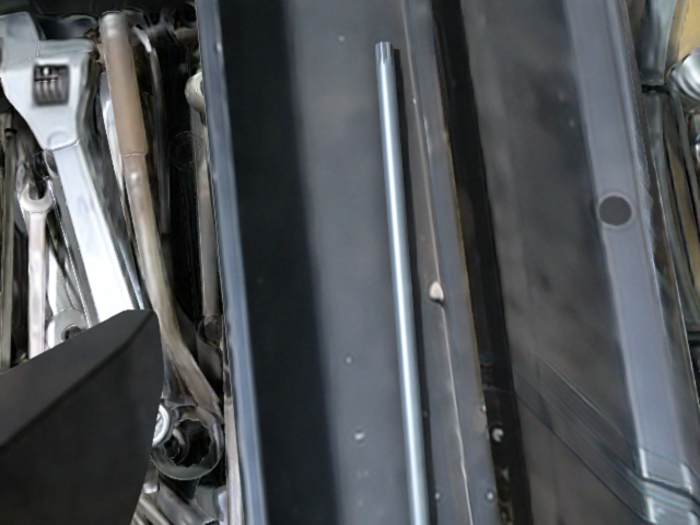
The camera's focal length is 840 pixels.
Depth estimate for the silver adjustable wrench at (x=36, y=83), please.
17 in
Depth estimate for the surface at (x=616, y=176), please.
12 in
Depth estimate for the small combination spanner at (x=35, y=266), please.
17 in
